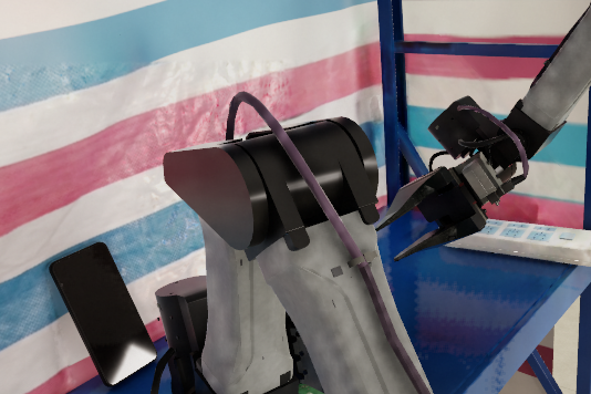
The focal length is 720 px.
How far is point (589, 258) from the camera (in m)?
1.06
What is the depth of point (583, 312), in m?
1.20
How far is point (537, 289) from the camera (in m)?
1.02
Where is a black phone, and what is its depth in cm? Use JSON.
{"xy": [117, 353], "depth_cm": 87.7}
